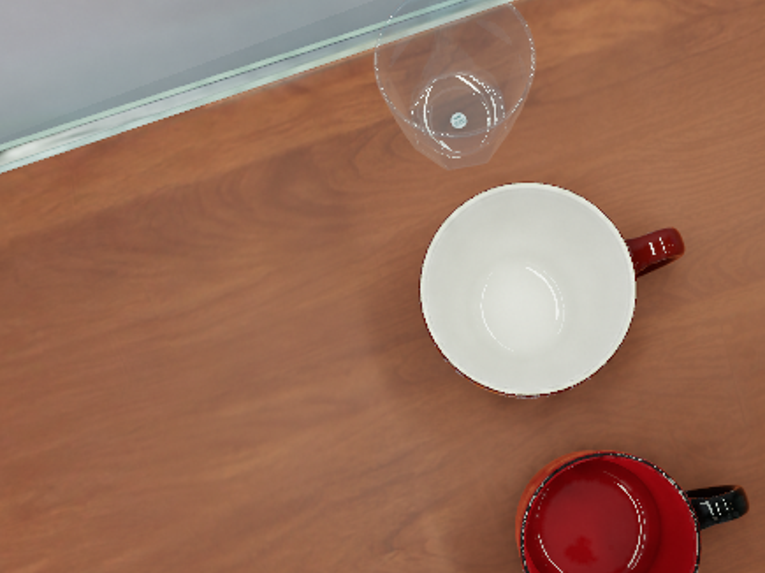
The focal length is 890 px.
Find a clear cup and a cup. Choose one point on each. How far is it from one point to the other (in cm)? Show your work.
Clear cup: pixel (431, 79), depth: about 54.0 cm
Cup: pixel (514, 282), depth: about 53.3 cm
Difference across the image: about 13.3 cm
Depth difference = 54.0 - 53.3 = 0.7 cm
Total distance = sqrt(difference across the image^2 + depth difference^2) = sqrt(13.3^2 + 0.7^2) = 13.3 cm
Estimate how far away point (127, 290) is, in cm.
54.7
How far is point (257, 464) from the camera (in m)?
0.53
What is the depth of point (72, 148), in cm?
57.8
